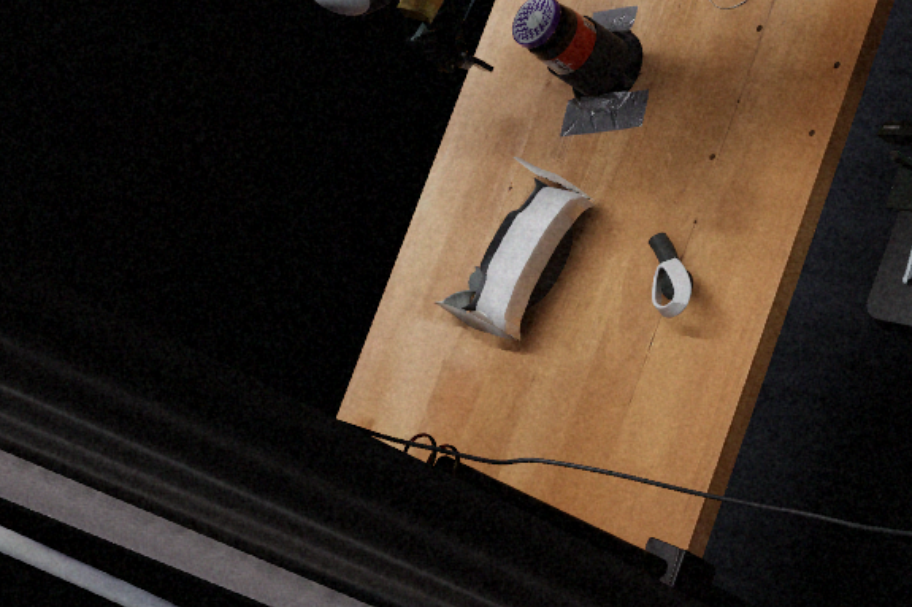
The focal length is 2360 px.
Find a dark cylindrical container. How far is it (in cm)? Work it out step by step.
Location: (581, 37)
Opposite edges: (548, 67), (583, 17)
Apparent size = √((583 - 548)² + (67 - 17)²) = 61 px
Real size ≈ 7.0 cm
Distance = focal length × real size / apparent size = 2360 × 7.0 / 61 = 270.8 cm
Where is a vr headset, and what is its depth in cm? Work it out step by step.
Location: (511, 284)
Opposite edges: (475, 329), (559, 175)
Apparent size = √((559 - 475)² + (329 - 175)²) = 175 px
Real size ≈ 20.0 cm
Distance = focal length × real size / apparent size = 2360 × 20.0 / 175 = 269.7 cm
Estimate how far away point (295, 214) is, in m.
3.130
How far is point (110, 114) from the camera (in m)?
2.902
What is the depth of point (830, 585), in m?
3.341
